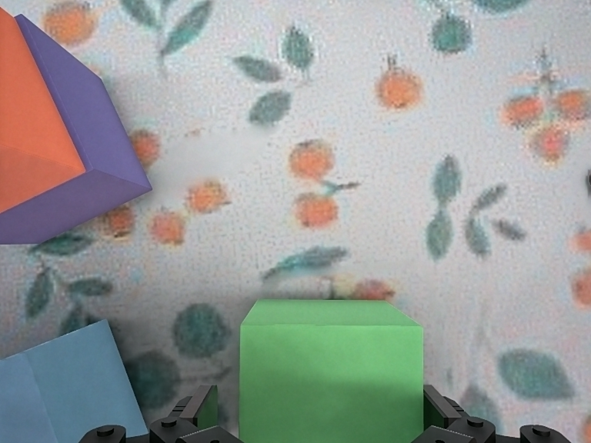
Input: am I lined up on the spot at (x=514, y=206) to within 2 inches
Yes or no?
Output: no
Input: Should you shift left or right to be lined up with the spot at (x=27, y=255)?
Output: left
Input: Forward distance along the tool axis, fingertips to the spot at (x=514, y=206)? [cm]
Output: 4.3
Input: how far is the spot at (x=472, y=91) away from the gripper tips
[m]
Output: 0.187
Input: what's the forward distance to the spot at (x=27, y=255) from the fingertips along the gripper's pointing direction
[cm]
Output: 4.5
